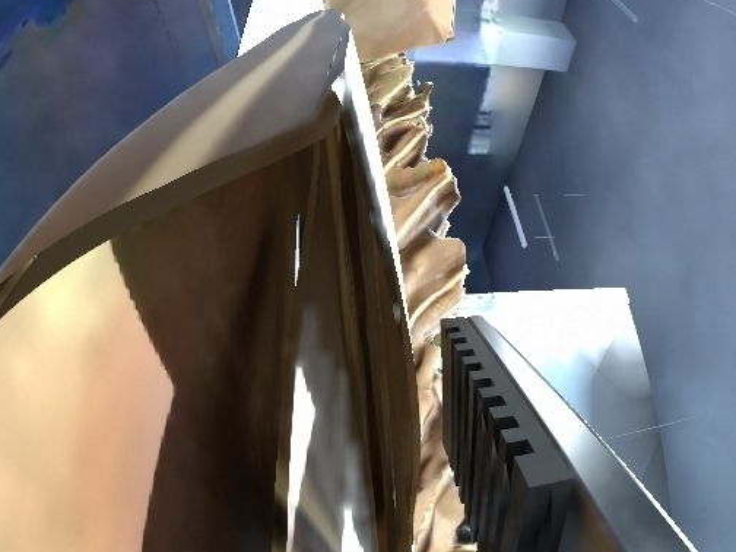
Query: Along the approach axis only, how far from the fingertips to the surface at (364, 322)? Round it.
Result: 33 cm
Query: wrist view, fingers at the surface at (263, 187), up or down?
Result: up
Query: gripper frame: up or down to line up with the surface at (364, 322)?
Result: down
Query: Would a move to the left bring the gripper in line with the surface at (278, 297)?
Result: yes
